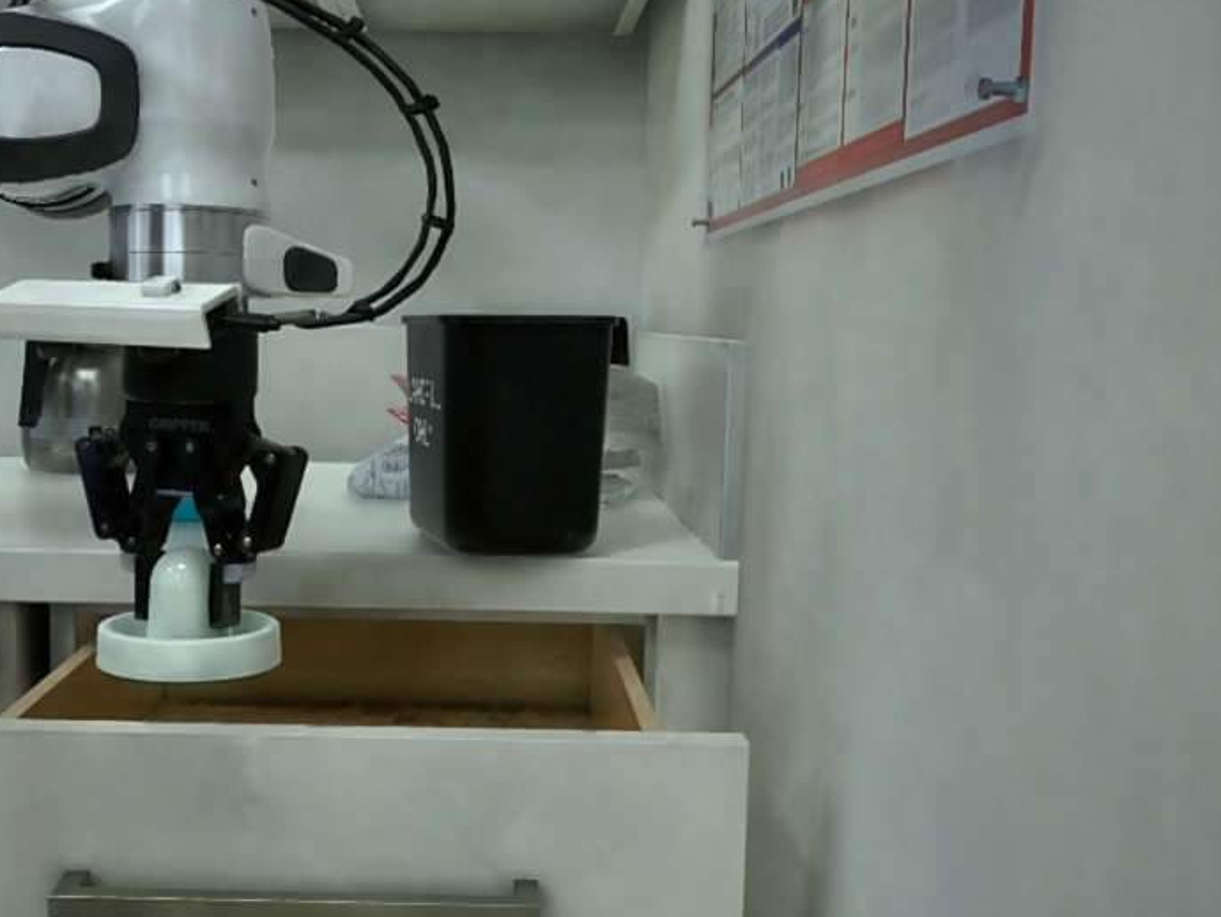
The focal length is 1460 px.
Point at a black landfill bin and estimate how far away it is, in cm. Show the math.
Location: (503, 423)
Opposite edges: (515, 315), (515, 555)
Size in pixels = 555 - 315 = 240 px
Actual size ~ 16.4 cm
Distance from the camera = focal length * actual size / size in pixels = 1460 * 16.4 / 240 = 99.8 cm
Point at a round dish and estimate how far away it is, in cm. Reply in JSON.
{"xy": [181, 616], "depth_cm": 79.8}
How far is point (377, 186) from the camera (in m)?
1.62
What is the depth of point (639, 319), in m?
1.63
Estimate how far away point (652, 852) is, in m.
0.73
